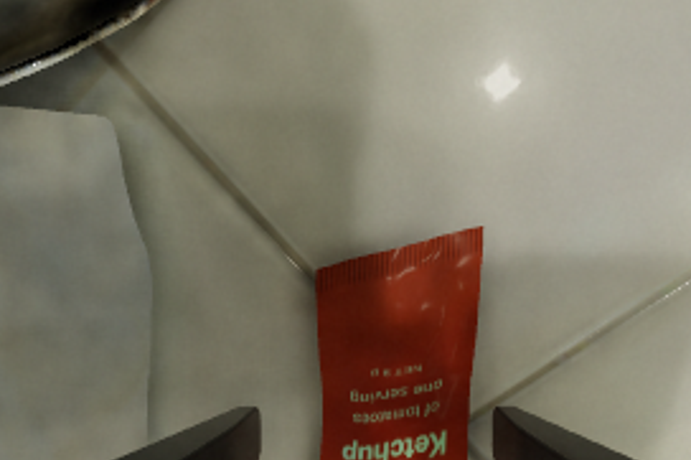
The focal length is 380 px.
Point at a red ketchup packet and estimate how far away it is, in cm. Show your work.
Location: (369, 311)
Opposite edges: (320, 367), (471, 367)
Size in the image = 471 − 320 = 151 px
Physical size ≈ 3.5 cm
Distance = focal length × physical size ÷ size in the image = 380 × 3.5 ÷ 151 = 8.8 cm
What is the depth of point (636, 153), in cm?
7.6
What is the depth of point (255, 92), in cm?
7.4
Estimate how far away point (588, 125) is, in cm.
7.5
